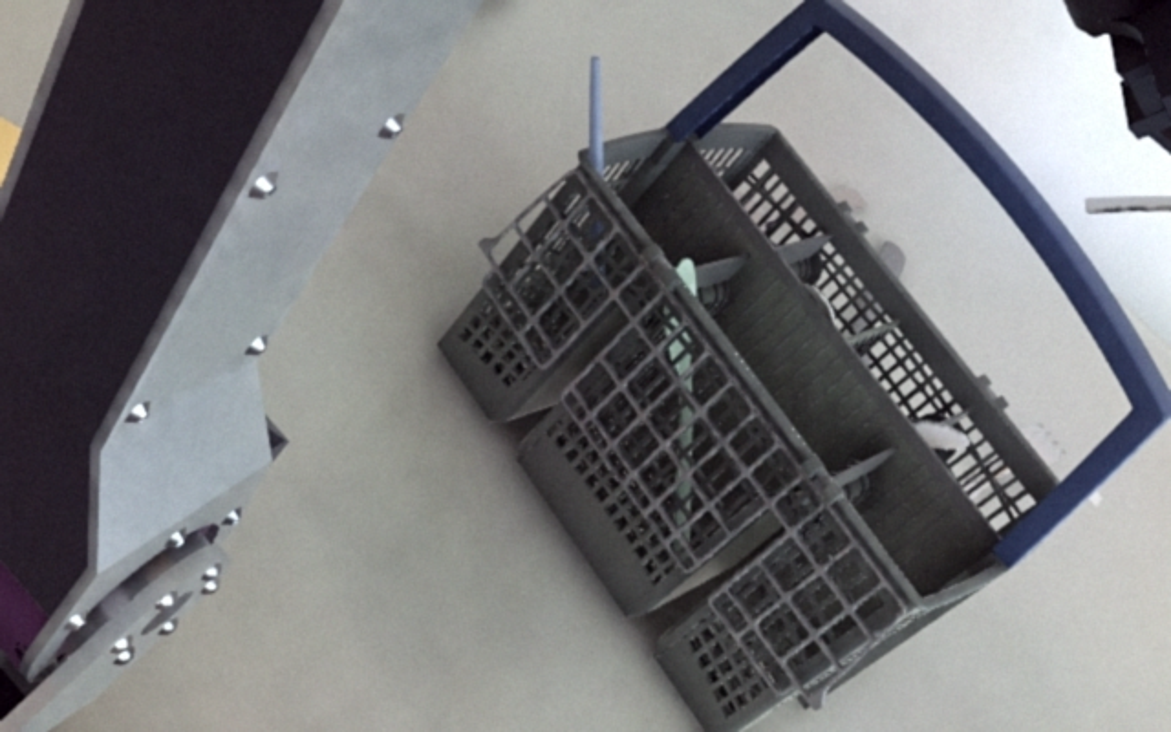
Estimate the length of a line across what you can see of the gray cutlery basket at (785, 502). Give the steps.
Physical size: about 23.0 cm
Edge pixels: (561, 526), (1039, 192)
Apparent size = sqrt((1039 - 561)^2 + (526 - 192)^2) = 583 px
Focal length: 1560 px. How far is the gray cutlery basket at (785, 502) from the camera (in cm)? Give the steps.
Distance = focal length * physical size / apparent size = 1560 * 23.0 / 583 = 61.5 cm
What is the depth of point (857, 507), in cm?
63.8
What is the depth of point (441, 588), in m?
0.587
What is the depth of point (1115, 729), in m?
0.794
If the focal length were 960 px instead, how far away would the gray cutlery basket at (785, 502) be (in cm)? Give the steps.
Distance = focal length * physical size / apparent size = 960 * 23.0 / 583 = 37.9 cm
